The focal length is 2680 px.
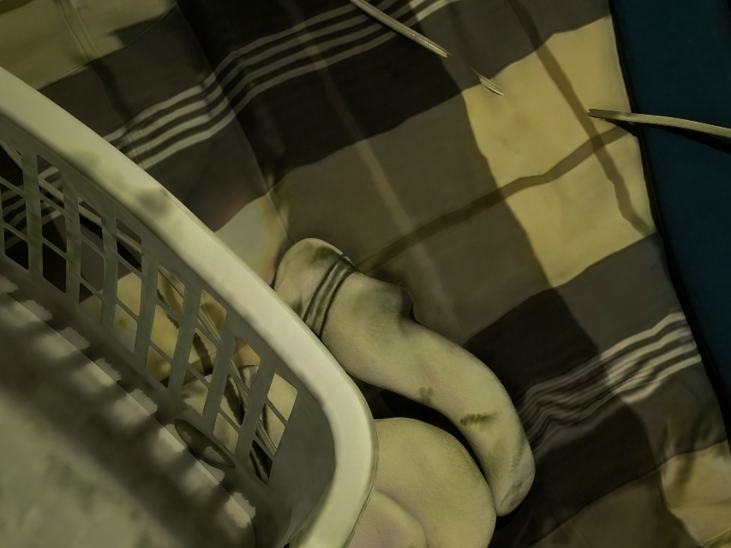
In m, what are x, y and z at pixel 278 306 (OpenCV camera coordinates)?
(-0.052, 0.020, 1.613)

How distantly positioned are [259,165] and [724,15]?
13.47 inches

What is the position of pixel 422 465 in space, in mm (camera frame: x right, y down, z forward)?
(38, 128, 1792)

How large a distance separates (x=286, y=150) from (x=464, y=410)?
0.715ft

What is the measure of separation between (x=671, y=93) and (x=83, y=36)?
421 mm

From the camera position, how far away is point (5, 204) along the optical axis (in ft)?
6.14

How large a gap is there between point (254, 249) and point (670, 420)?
311 mm

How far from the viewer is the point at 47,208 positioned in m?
1.87

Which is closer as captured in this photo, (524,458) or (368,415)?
(368,415)

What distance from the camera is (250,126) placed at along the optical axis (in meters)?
1.86

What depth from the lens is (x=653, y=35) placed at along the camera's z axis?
6.146ft

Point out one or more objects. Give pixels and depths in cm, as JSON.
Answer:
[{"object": "white sock", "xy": [361, 330], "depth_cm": 180.7}, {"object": "white laundry basket", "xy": [12, 382], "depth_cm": 185.4}]

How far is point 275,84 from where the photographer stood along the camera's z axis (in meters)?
1.86

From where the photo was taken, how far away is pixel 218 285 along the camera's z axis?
1617 mm

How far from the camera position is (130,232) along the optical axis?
1868 mm

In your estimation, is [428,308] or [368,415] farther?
[428,308]

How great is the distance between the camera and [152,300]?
5.668 feet
